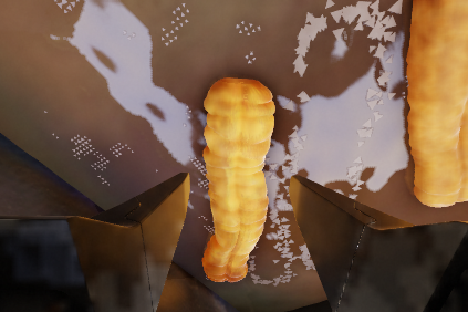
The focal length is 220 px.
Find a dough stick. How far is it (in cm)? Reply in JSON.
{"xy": [229, 179], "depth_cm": 15.6}
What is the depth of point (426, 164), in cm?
15.4
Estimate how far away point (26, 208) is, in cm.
13.5
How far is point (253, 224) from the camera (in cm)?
17.6
